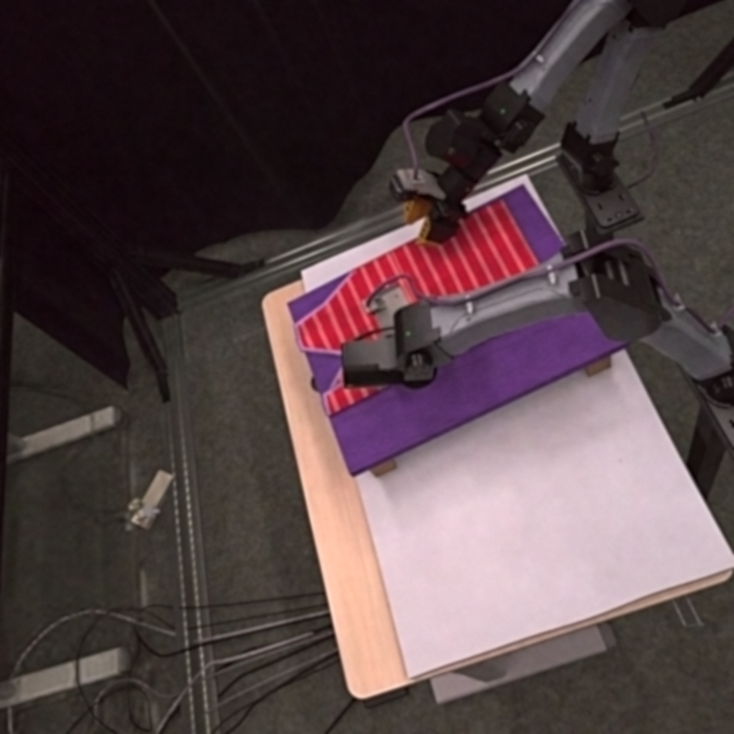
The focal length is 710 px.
For the point at 259,685 and the point at 31,263, whose distance to the camera is larger?
a) the point at 31,263
b) the point at 259,685
a) the point at 31,263
camera to the point at 674,343 distance pls
a) 1.51 meters
b) 0.52 meters
c) 0.89 meters
d) 0.31 meters
c) 0.89 meters
How far is the point at 74,610 located from the point at 25,691?
a) 0.57 meters
b) 0.36 meters
c) 0.14 meters
d) 0.23 meters
d) 0.23 meters
depth from camera for the point at 692,194
a) 4.32 meters
b) 1.98 meters
b) 1.98 meters
Roughly how far is the point at 692,194 from the point at 674,343 in the actual scene?
a) 1.29 meters
b) 2.24 meters
a) 1.29 meters
Guess how far the point at 155,335 is from the lens.
a) 4.19 meters
b) 0.73 meters
c) 2.34 meters
d) 1.31 meters
c) 2.34 meters
If I'm looking through this camera, how far away is the point at 74,610?
a) 2.00 meters
b) 0.51 meters
c) 0.80 meters
d) 1.27 meters
a) 2.00 meters
